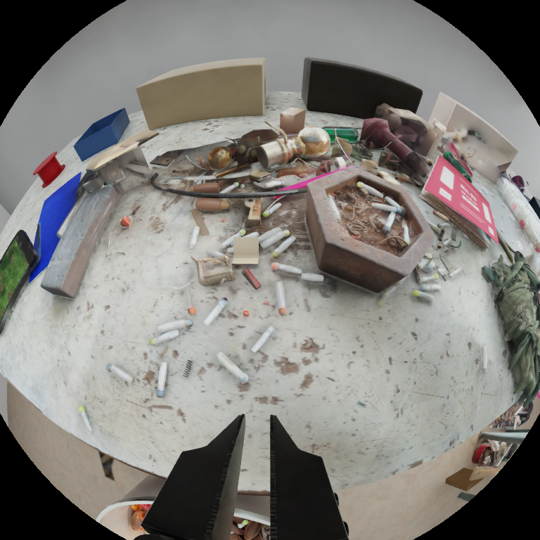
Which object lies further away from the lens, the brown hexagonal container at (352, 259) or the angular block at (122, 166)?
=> angular block
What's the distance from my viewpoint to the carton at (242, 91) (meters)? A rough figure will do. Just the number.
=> 0.28
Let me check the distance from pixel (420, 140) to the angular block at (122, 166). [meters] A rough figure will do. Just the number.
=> 0.49
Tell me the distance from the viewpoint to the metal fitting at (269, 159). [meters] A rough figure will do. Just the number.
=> 0.21
